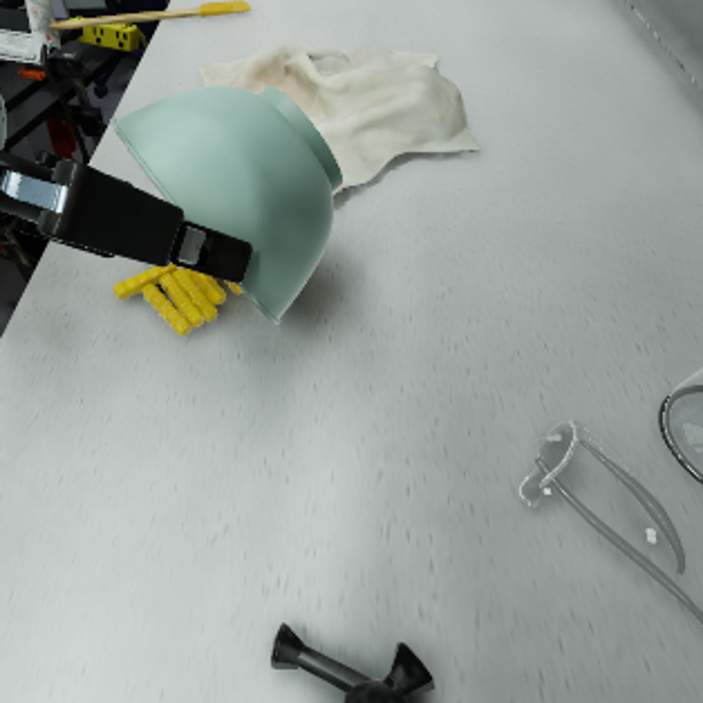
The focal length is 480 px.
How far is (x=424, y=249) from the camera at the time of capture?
408 mm

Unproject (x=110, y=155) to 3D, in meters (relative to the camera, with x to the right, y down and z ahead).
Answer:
(-0.248, -0.202, 0.422)

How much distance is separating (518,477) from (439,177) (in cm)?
26.5

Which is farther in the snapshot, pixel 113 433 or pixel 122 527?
pixel 113 433

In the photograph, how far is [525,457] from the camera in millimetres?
332

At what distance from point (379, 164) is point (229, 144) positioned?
0.247 metres

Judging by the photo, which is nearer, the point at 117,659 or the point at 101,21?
the point at 117,659

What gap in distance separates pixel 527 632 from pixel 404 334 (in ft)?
0.563

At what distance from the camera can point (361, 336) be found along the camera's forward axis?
35.7cm

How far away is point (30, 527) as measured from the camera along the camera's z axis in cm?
25.6

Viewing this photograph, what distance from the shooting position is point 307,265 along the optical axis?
27.9 centimetres

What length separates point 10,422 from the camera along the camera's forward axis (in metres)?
0.280

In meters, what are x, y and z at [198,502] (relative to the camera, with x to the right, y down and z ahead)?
(-0.095, 0.086, 0.282)

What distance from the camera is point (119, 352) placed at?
318 millimetres

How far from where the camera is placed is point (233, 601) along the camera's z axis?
0.863ft

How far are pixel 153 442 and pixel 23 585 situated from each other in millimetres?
100

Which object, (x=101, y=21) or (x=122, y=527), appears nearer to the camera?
(x=122, y=527)
